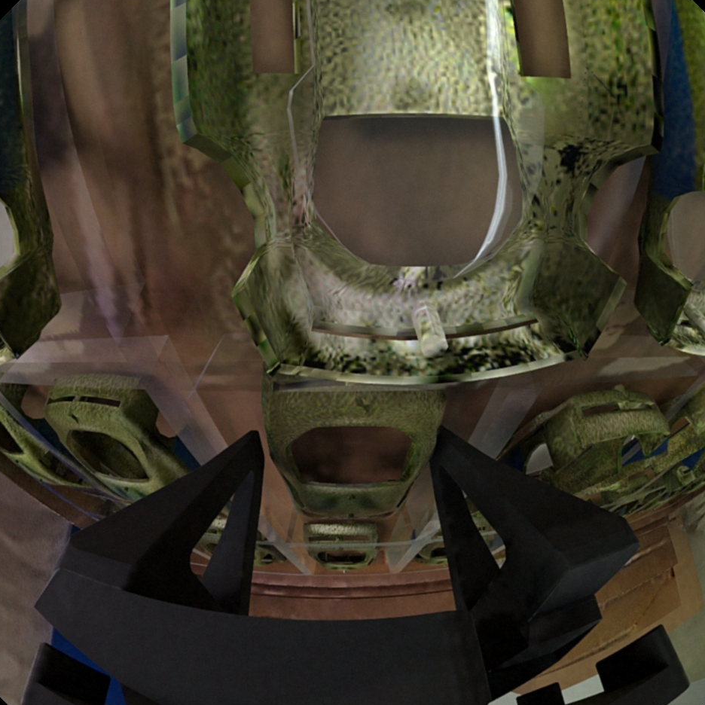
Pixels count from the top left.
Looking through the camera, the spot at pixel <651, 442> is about 8.5 centimetres away.
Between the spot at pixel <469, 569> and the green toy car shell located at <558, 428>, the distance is 4.9 centimetres.
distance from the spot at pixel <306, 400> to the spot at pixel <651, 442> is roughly 12.0 centimetres
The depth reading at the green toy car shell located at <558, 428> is 8.4 centimetres.
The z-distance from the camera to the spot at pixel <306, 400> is 7.7 centimetres.
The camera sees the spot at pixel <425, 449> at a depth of 8.9 centimetres.
